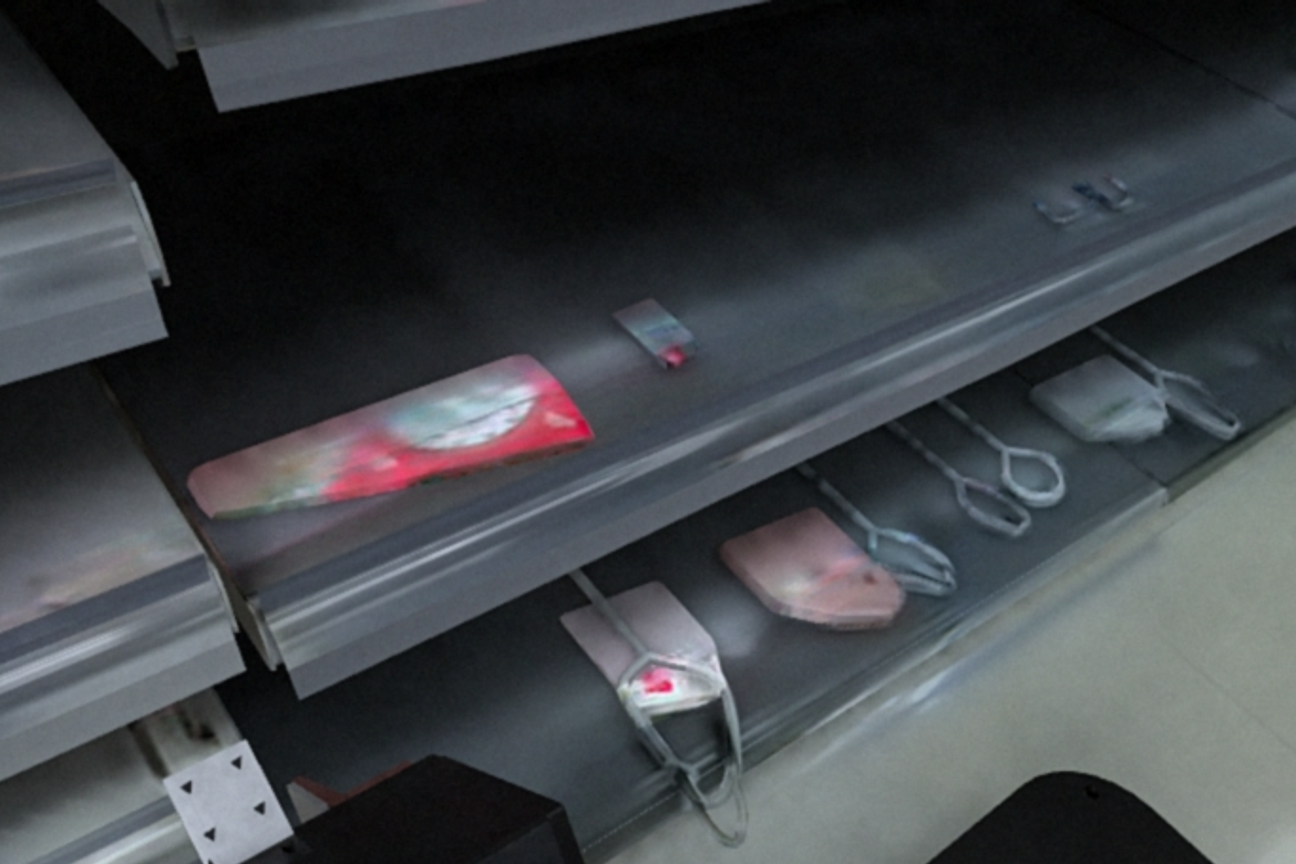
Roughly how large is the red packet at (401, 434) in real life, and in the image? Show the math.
Physical size ~ 23.7 cm
Opposite edges: (187, 482), (570, 397)
Size in the image = sqrt((570 - 187)**2 + (482 - 397)**2) = 392 px
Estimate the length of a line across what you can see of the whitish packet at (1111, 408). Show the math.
Physical size ~ 13.8 cm
Opposite edges: (1064, 373), (1147, 435)
Size in the image = sqrt((1147 - 1064)**2 + (435 - 373)**2) = 104 px
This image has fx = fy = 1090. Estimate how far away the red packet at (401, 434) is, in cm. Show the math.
Depth = focal length * physical size / size in the image = 1090 * 23.7 / 392 = 65.9 cm
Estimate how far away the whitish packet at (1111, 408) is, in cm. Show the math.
Depth = focal length * physical size / size in the image = 1090 * 13.8 / 104 = 144.6 cm
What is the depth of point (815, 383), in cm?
76.6
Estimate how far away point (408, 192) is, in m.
0.852
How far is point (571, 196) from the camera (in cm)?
87.8
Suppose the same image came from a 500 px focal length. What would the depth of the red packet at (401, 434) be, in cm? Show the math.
Depth = focal length * physical size / size in the image = 500 * 23.7 / 392 = 30.2 cm
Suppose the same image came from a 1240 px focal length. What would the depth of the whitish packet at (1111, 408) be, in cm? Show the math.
Depth = focal length * physical size / size in the image = 1240 * 13.8 / 104 = 164.5 cm
